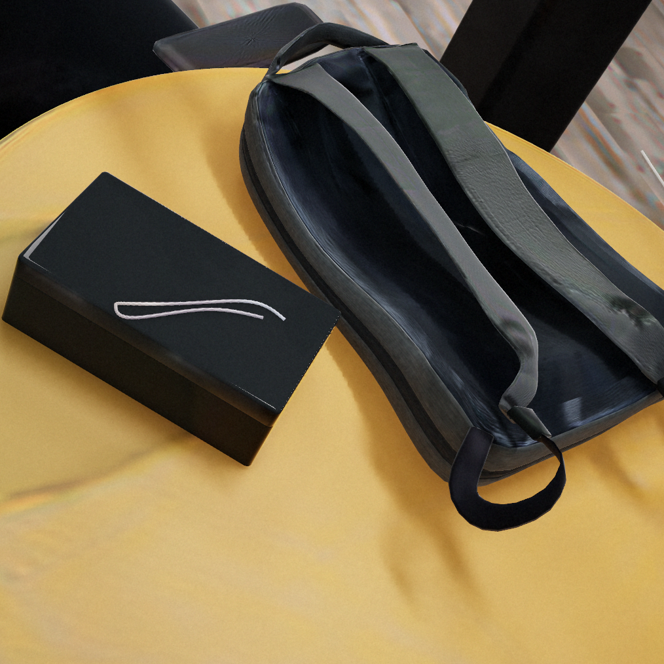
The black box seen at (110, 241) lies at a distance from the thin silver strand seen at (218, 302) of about 103 mm.
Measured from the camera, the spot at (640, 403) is 1128 mm away.
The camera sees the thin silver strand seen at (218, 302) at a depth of 1024 mm.
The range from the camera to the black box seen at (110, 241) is 1025 mm.
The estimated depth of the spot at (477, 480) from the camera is 980 mm.
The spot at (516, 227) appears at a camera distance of 1178 mm.
